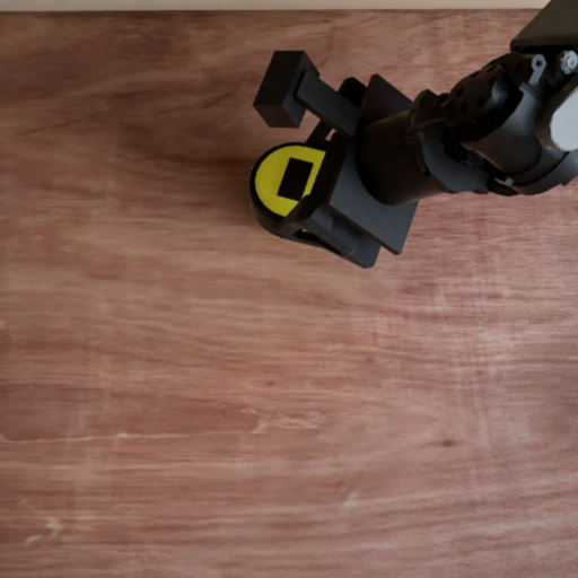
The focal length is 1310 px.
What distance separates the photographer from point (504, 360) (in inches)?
36.37

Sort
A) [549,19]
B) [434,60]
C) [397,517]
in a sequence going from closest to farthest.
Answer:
[549,19] → [397,517] → [434,60]

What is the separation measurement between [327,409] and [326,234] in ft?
0.431

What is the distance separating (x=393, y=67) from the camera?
1.021 meters

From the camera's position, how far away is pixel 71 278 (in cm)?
95.1

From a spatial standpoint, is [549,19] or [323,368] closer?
[549,19]

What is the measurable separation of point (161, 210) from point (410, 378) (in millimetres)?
223

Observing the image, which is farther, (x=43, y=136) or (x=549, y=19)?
(x=43, y=136)

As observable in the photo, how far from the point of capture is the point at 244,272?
95.2 centimetres

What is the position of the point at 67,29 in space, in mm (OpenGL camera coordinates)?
(-176, 205, -1037)

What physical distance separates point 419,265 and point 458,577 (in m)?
0.226

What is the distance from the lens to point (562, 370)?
920 mm

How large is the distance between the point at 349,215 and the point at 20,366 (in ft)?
0.867

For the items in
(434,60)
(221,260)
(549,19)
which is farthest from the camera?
(434,60)

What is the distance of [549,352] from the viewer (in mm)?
926

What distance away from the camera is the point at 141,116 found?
39.56 inches

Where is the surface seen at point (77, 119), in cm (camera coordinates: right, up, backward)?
(-16.2, 13.0, -100.4)

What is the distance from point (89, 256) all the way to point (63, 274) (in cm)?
2.3

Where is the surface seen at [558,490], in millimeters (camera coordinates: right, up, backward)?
(182, -136, -886)

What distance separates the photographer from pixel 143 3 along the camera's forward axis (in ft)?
3.396

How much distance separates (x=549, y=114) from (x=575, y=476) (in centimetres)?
28.4

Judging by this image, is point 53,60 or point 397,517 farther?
point 53,60

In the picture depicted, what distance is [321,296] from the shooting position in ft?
3.098
